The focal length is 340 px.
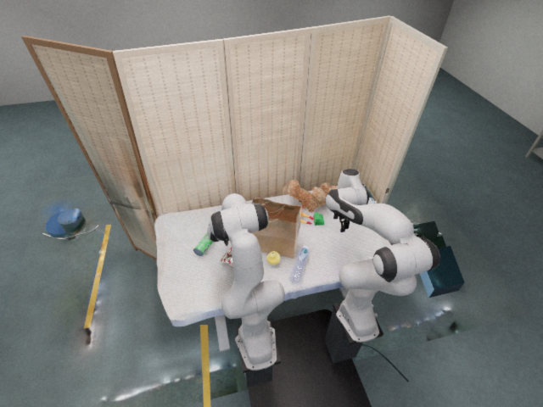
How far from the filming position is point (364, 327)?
5.040 ft

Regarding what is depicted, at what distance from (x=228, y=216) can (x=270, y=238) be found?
67.3cm

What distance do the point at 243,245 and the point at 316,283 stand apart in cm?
76.0

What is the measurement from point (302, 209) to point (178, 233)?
0.790m

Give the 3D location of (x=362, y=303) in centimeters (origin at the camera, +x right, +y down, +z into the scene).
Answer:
(40.8, 45.0, 150.7)

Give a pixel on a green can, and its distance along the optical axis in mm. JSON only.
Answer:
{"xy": [203, 246], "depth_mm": 1890}

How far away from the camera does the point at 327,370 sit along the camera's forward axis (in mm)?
2026

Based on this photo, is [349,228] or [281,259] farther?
[349,228]

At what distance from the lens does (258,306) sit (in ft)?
4.238

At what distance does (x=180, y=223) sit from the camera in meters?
2.088

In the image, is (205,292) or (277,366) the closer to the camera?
(205,292)

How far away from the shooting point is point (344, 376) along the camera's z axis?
2.000m

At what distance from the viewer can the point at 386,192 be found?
2286 mm

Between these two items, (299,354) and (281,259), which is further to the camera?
(299,354)

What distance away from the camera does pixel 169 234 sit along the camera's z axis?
2025 millimetres

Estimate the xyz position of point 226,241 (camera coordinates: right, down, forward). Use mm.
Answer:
(-245, 208, 1857)

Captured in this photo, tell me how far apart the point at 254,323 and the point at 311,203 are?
37.11 inches

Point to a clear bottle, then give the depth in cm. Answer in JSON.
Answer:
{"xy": [303, 252], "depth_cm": 187.1}

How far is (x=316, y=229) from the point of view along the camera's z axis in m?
2.065

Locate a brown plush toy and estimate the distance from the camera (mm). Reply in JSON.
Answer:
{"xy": [304, 197], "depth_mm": 2112}
